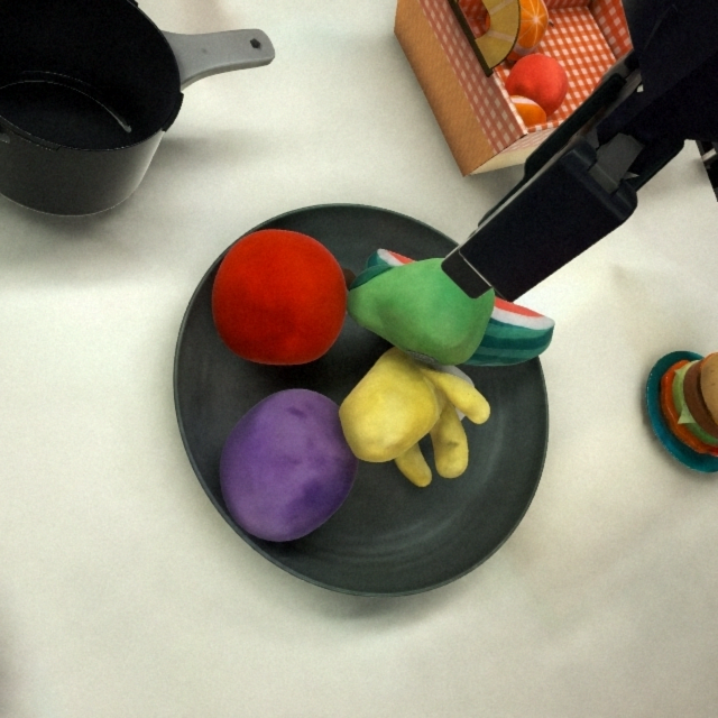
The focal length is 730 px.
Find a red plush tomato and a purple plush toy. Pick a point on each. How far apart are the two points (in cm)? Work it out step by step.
Red plush tomato: at (297, 315), depth ≈ 39.9 cm
Purple plush toy: at (294, 433), depth ≈ 38.9 cm
Offset in the image plane ≈ 6.3 cm
Depth offset = 39.9 - 38.9 = 1.0 cm
Distance = √(offset in the image plane² + depth offset²) = √(6.3² + 1.0²) = 6.4 cm
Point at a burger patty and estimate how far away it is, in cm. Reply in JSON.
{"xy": [695, 399], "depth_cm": 54.3}
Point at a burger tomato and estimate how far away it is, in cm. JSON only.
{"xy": [680, 429], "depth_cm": 55.4}
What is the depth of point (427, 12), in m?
0.53
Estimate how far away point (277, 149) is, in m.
0.52
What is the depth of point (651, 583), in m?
0.53
